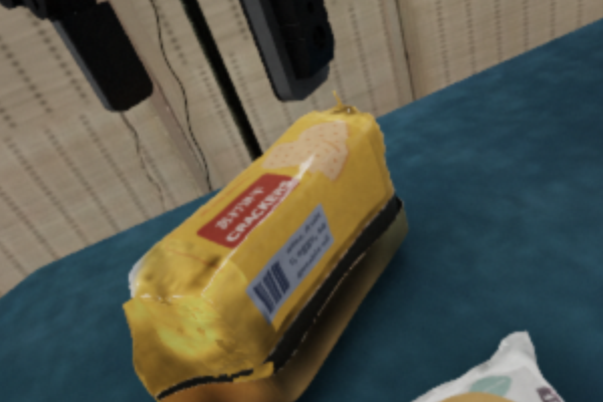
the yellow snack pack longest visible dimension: 0.135 metres.
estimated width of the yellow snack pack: 0.079 metres.
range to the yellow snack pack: 0.186 metres.
